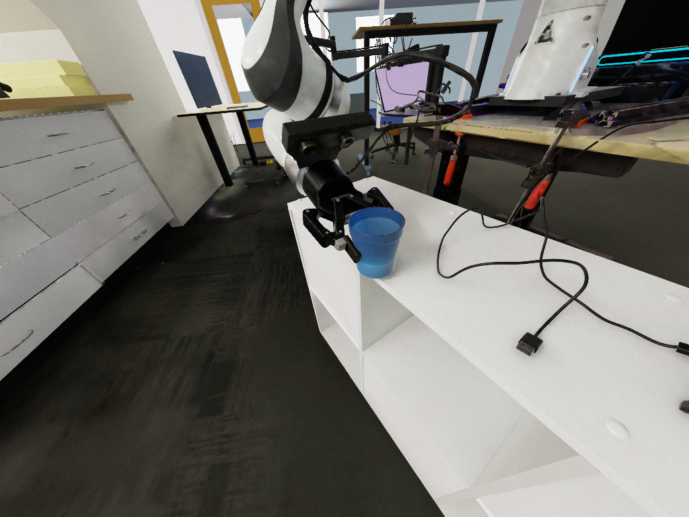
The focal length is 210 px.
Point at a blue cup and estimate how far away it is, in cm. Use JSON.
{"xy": [383, 238], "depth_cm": 25.7}
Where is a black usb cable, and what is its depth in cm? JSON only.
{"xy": [525, 347], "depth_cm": 21.2}
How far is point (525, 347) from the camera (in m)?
0.212
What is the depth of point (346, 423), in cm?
68.1
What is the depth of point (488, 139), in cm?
58.9
